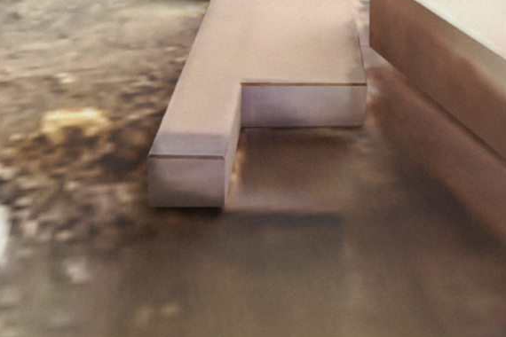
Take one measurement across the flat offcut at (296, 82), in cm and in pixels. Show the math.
Physical size ≈ 9.3 cm
Endpoints: (176, 82), (367, 82)
Size in the image = 367 − 176 = 191 px
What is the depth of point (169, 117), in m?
0.317
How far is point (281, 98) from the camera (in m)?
0.354
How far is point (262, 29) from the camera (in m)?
0.406
